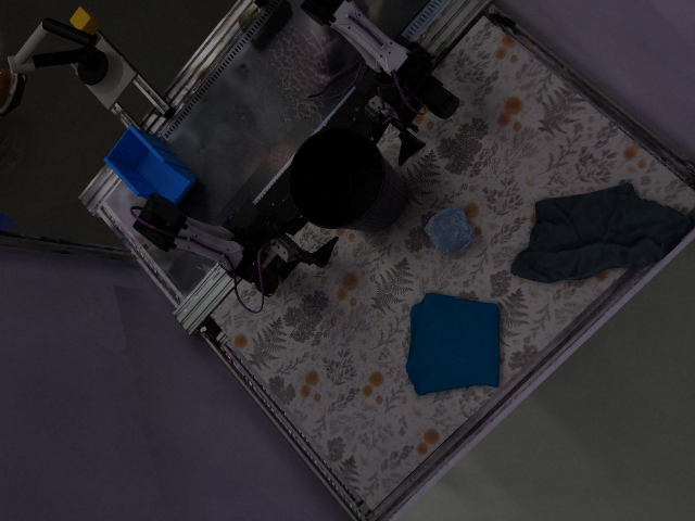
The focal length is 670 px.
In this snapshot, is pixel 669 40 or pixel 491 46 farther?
pixel 491 46

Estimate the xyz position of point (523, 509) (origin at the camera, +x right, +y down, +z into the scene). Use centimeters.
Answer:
(60.7, 85.8, 230.0)

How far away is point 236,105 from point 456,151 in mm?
669

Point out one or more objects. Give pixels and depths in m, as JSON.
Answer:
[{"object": "light blue crumpled bag", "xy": [443, 227], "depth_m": 1.633}, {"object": "black trash bin", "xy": [352, 173], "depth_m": 1.801}, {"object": "blue container", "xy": [137, 145], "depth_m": 1.976}, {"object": "grey blue crumpled cloth", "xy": [557, 253], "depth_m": 1.586}, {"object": "bright blue folded cloth", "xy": [460, 348], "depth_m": 1.650}]

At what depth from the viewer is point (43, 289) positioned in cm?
157.9

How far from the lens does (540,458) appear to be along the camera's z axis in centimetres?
229.5

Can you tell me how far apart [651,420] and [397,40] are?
1461 millimetres

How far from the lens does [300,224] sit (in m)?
1.688

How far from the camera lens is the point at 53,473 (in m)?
1.159

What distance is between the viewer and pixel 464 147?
1.702 m

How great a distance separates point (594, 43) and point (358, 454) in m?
1.127

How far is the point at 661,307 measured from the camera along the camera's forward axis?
2.202 m

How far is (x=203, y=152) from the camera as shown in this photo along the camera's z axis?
1968 mm

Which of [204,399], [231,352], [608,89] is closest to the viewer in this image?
[608,89]

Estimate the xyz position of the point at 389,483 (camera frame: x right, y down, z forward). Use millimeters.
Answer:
(106, 567, 1698)

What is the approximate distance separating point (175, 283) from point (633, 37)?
135.7cm

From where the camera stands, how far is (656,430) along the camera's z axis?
2178 mm

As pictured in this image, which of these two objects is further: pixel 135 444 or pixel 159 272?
pixel 159 272
